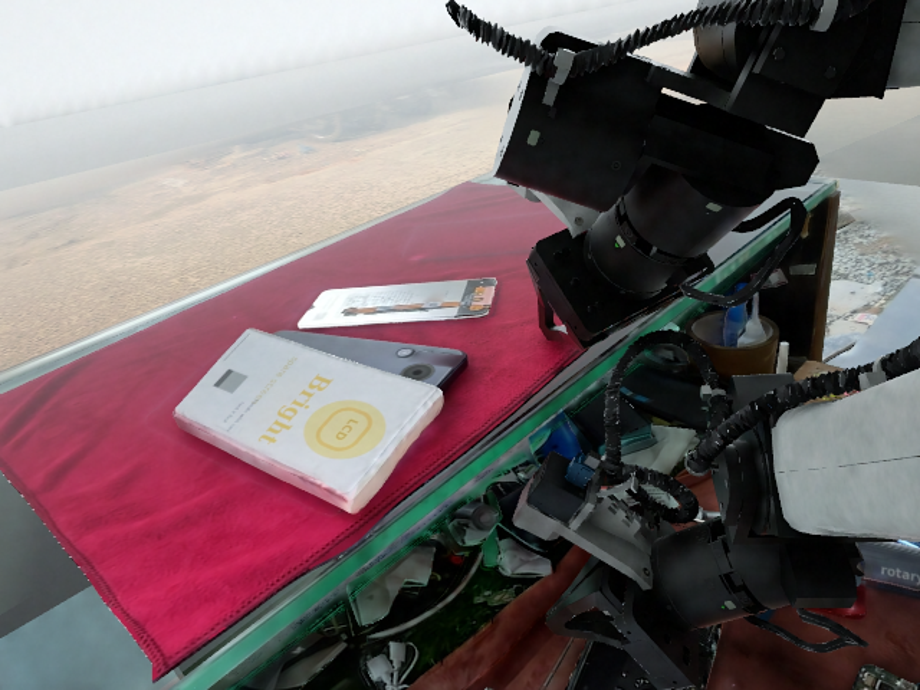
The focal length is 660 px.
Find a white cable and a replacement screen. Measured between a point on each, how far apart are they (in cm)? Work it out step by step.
White cable: at (384, 664), depth ≈ 49.8 cm
Replacement screen: at (470, 295), depth ≈ 56.0 cm
Difference across the image ≈ 29.0 cm
Depth difference = 56.0 − 49.8 = 6.2 cm
Distance = √(difference across the image² + depth difference²) = √(29.0² + 6.2²) = 29.7 cm
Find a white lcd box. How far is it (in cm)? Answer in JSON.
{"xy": [304, 411], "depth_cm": 40.3}
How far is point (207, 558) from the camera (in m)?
0.335
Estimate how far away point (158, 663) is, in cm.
28.4
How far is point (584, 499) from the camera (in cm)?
39.5
